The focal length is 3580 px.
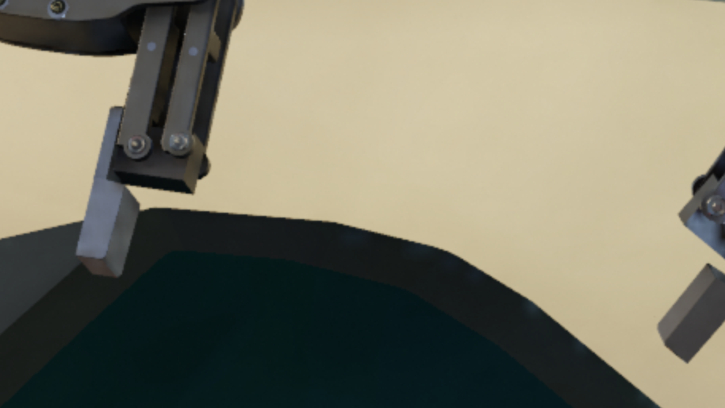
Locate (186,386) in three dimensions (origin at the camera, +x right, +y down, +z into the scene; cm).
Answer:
(-4.3, 4.5, 87.8)

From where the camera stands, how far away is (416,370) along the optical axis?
888 mm

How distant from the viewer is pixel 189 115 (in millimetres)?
846

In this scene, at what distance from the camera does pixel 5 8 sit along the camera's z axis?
33.81 inches

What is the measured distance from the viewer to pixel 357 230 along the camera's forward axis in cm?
93.5

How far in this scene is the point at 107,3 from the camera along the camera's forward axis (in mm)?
854

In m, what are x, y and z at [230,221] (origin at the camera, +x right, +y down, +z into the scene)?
(-0.034, 0.005, 0.939)

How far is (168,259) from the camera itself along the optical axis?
923 mm

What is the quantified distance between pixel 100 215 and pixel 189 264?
0.266ft

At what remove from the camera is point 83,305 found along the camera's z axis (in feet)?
2.988

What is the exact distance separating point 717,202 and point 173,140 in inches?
5.49

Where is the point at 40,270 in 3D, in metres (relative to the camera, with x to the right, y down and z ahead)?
(-0.085, 0.018, 0.947)

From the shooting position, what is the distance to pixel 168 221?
3.085 feet

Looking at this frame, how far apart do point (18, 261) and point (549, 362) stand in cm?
15.2

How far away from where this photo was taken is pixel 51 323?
907 mm
